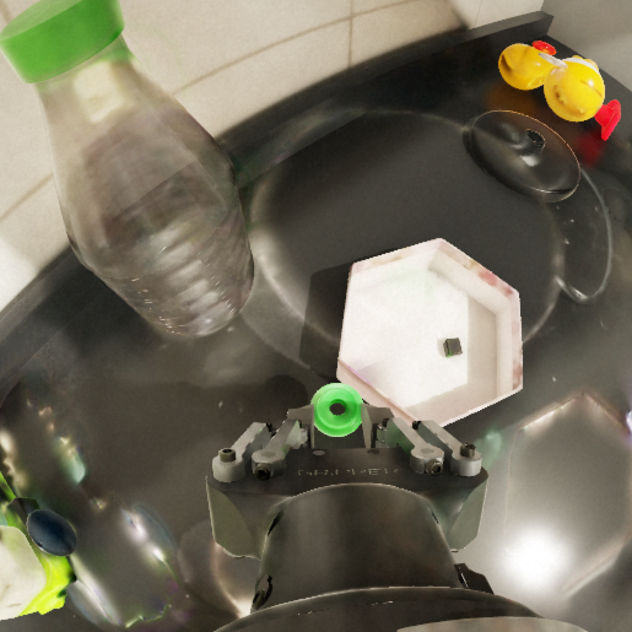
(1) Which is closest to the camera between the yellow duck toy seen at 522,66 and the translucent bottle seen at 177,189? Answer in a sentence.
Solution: I'd say the translucent bottle.
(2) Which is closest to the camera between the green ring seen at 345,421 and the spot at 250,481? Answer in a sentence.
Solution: I'd say the spot at 250,481.
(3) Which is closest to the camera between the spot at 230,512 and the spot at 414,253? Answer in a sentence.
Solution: I'd say the spot at 230,512.
